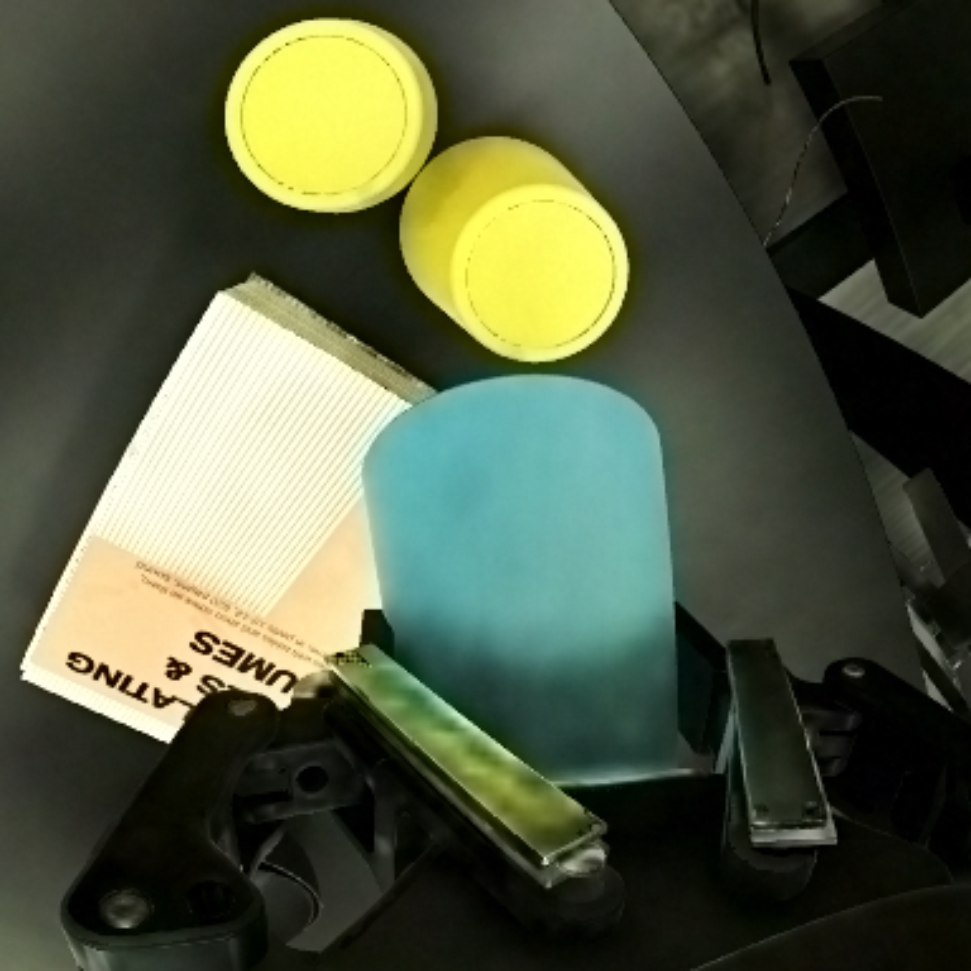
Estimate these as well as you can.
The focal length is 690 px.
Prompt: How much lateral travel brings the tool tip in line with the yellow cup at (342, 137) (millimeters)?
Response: Left by 45 millimetres.

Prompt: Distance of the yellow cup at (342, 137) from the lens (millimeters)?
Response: 179 millimetres.

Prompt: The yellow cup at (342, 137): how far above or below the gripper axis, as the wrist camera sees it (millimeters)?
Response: Up by 129 millimetres.

